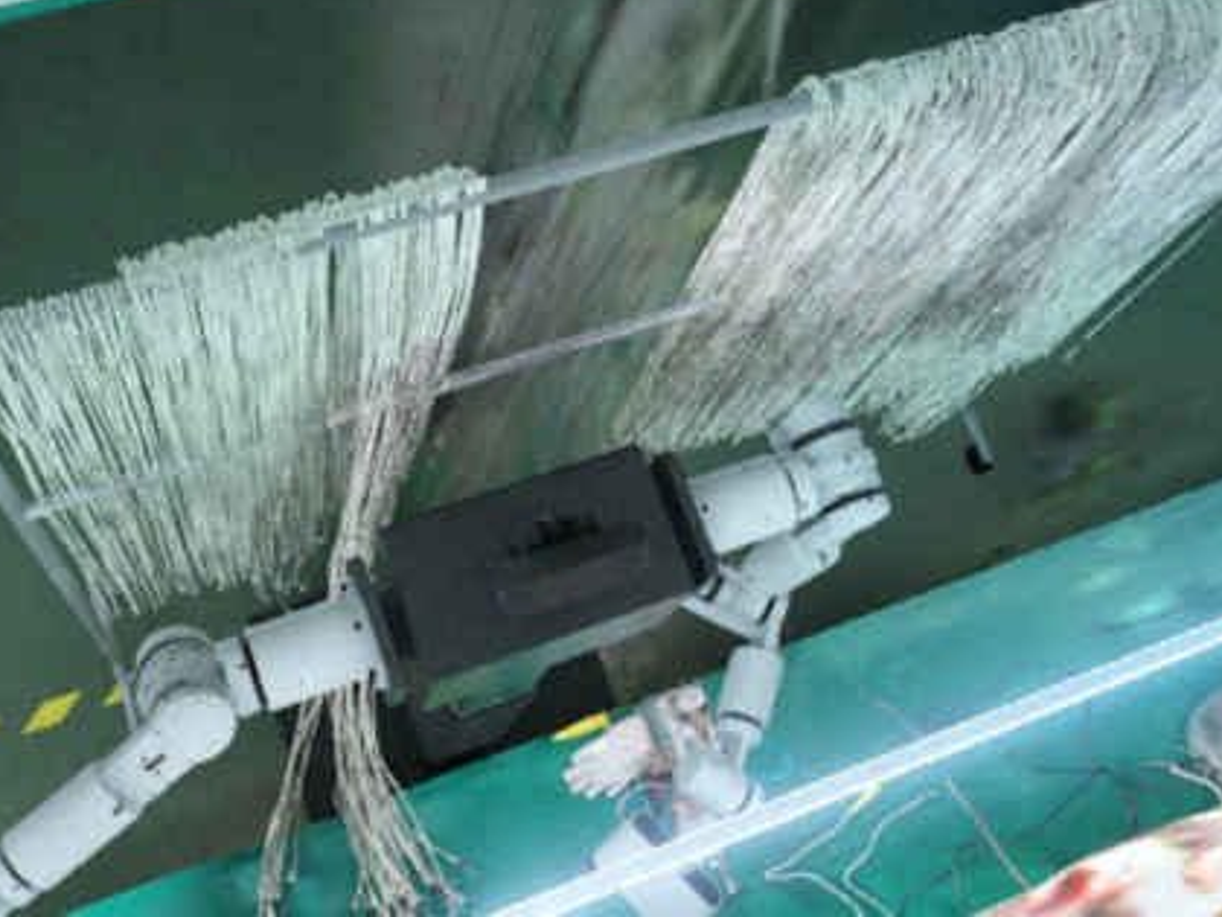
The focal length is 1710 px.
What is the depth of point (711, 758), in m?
2.150
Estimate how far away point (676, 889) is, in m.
2.228
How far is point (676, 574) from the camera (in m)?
1.873
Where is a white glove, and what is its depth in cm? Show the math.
Position in the image: (629, 755)
Opposite edges: (574, 794), (645, 723)
Span in pixels = sqrt((645 - 574)^2 + (794 - 723)^2) = 100 px
Physical span ≈ 15.8 cm
Depth = focal length * physical span / span in pixels = 1710 * 15.8 / 100 = 270.2 cm
